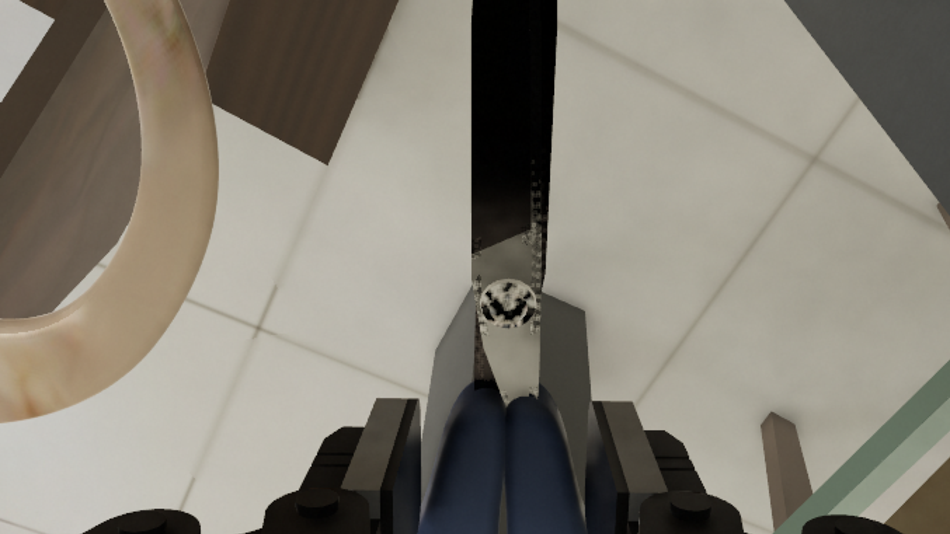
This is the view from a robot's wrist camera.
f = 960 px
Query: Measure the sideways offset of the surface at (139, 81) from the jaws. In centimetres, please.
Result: left: 6.9 cm
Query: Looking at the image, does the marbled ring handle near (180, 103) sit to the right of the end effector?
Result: no
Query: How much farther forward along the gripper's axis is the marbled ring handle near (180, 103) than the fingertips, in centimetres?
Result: approx. 5.1 cm
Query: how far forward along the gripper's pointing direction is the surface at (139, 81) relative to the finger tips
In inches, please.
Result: approx. 2.0 in
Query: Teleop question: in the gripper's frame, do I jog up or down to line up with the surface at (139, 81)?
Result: up
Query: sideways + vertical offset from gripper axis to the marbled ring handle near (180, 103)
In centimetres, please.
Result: left: 6.2 cm, then up: 5.5 cm
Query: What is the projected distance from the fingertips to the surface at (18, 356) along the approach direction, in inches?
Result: approx. 2.8 in
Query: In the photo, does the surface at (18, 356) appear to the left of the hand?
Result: yes
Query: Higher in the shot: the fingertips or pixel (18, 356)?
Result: pixel (18, 356)
